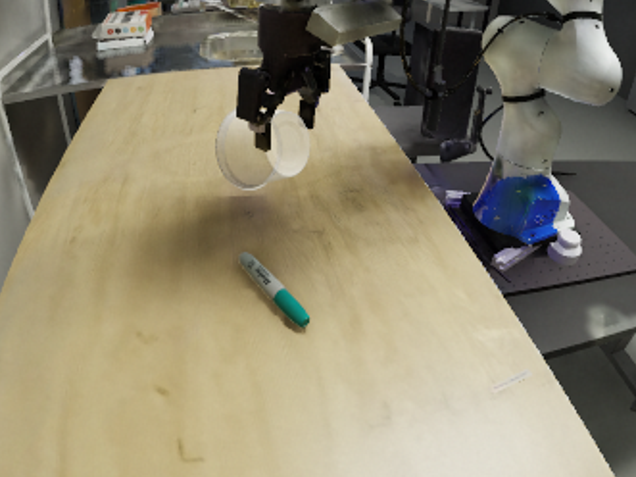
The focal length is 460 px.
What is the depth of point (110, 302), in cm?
48.8
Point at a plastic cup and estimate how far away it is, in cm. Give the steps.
Pixel: (273, 166)
Edge pixels: (215, 149), (309, 149)
Apparent size = 309 - 215 = 94 px
Actual size: about 12.3 cm
Distance from the camera = focal length * actual size / apparent size = 460 * 12.3 / 94 = 60.2 cm
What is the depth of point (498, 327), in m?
0.523
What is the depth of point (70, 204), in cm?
62.8
